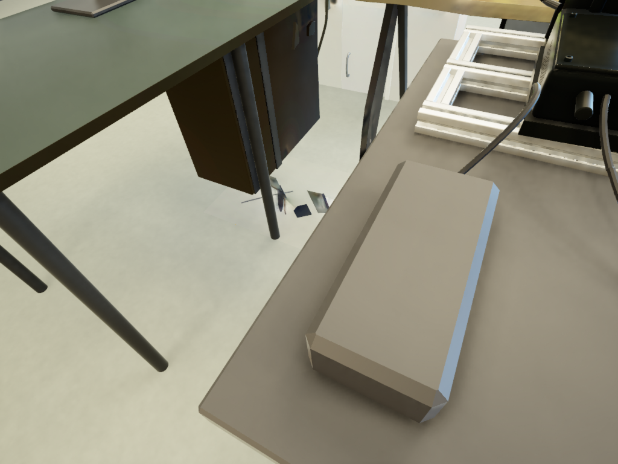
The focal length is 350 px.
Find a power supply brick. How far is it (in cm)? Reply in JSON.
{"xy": [404, 264], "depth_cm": 16.9}
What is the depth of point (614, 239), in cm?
21.5
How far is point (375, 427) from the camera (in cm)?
15.5
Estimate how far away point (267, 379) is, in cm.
17.2
